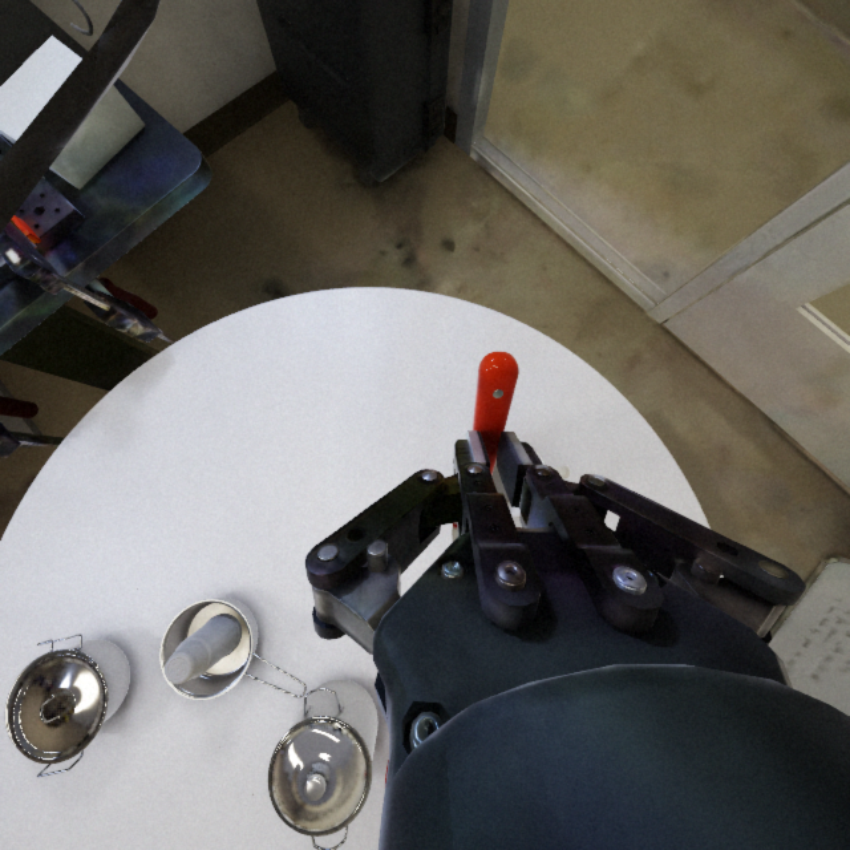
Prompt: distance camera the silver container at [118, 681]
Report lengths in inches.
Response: ~13.9 inches.

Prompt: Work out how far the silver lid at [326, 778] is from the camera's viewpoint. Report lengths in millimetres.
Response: ~292 millimetres.

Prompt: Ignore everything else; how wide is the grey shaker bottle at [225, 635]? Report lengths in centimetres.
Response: ~3.9 centimetres.

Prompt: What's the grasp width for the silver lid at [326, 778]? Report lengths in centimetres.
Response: ~9.4 centimetres.

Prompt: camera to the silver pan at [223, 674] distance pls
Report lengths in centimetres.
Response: ~37.1 centimetres.

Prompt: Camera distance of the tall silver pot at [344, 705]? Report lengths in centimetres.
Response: ~32.9 centimetres.

